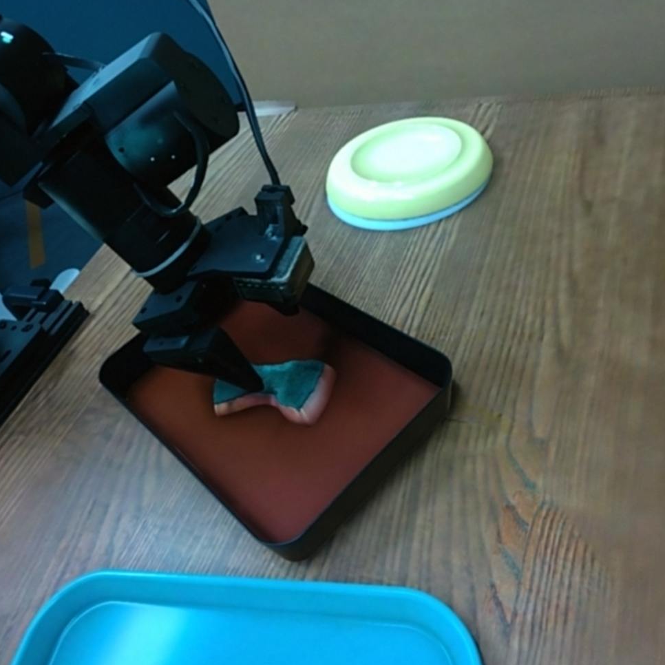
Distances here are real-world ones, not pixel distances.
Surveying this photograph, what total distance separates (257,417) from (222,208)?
34.0 centimetres

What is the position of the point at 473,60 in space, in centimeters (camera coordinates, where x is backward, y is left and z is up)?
(-75.2, -16.8, 32.3)

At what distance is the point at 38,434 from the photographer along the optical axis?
0.583 metres

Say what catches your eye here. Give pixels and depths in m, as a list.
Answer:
- plate (356, 222): 0.666 m

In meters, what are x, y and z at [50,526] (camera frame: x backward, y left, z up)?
(-0.506, 0.225, -0.155)

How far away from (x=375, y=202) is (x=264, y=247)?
0.268 metres

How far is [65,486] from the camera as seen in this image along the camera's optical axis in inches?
20.90

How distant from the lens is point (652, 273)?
1.704ft

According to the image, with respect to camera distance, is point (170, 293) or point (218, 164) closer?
point (170, 293)

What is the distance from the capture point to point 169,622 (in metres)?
0.420

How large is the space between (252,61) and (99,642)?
72.5cm

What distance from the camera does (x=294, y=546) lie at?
0.398 metres

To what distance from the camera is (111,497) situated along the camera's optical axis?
51.0 centimetres

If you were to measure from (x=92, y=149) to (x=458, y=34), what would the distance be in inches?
20.26

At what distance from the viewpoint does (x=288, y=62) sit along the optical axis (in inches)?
33.22

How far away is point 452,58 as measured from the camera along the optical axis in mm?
760

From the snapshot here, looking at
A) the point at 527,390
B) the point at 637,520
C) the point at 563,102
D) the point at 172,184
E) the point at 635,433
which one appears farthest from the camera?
the point at 172,184

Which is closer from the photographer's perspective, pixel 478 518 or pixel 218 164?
pixel 478 518
